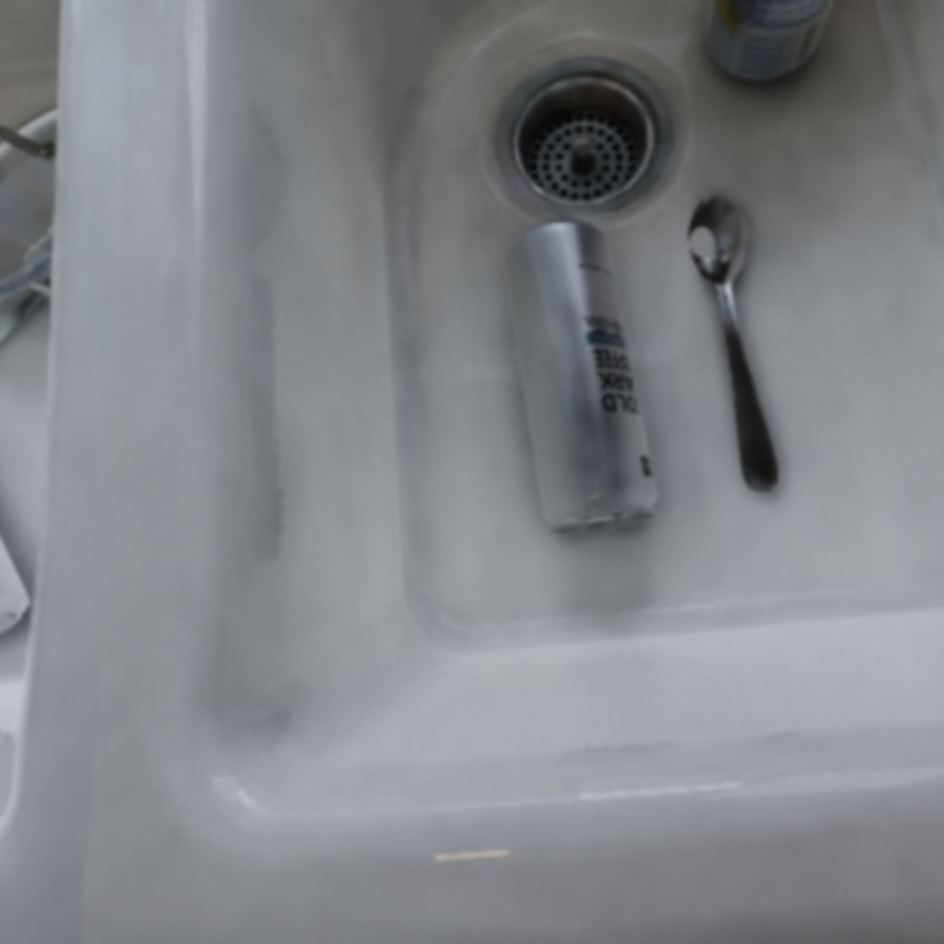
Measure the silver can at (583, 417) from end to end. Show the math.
Actual span ≈ 15.7 cm
Opposite edges: (545, 221), (605, 528)
Span in the image = √((605 − 545)² + (528 − 221)²) = 313 px
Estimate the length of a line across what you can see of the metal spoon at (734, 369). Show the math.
Actual span ≈ 17.4 cm
Opposite edges: (712, 194), (750, 489)
Span in the image = √((750 − 712)² + (489 − 194)²) = 297 px
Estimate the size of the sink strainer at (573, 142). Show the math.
Actual span ≈ 8.7 cm
Opposite edges: (514, 142), (653, 142)
Span in the image = 653 − 514 = 139 px
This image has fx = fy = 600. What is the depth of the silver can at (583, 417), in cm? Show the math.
Depth = focal length × actual span ÷ span in the image = 600 × 15.7 ÷ 313 = 30.1 cm
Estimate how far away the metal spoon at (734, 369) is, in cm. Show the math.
Depth = focal length × actual span ÷ span in the image = 600 × 17.4 ÷ 297 = 35.2 cm
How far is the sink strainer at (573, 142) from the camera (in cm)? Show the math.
Depth = focal length × actual span ÷ span in the image = 600 × 8.7 ÷ 139 = 37.6 cm
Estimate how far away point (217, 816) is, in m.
0.131
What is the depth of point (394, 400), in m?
0.332
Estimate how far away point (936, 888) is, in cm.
12.0
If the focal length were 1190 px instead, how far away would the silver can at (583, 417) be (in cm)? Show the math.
Depth = focal length × actual span ÷ span in the image = 1190 × 15.7 ÷ 313 = 59.7 cm
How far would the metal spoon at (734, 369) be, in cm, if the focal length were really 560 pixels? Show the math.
Depth = focal length × actual span ÷ span in the image = 560 × 17.4 ÷ 297 = 32.8 cm
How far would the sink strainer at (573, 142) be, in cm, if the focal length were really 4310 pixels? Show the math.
Depth = focal length × actual span ÷ span in the image = 4310 × 8.7 ÷ 139 = 269.8 cm
